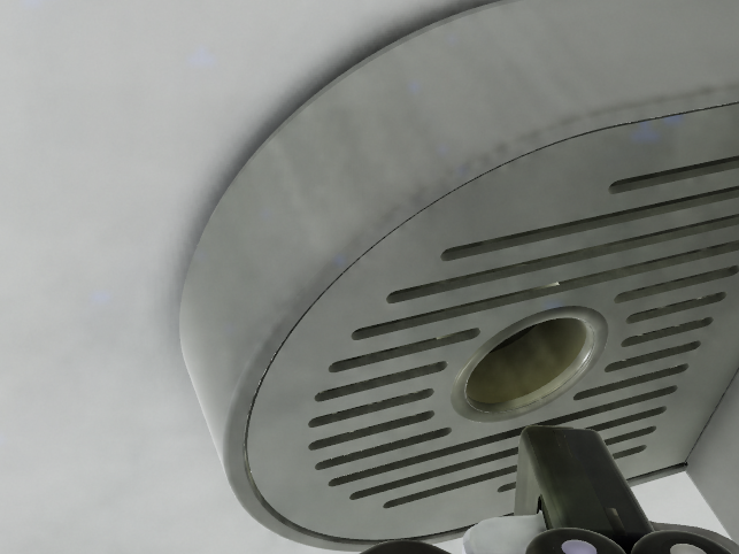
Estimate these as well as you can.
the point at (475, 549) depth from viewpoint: 5 inches
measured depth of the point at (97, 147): 6 inches
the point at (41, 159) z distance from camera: 6 inches
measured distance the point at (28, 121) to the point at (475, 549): 3 inches
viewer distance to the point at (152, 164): 6 inches
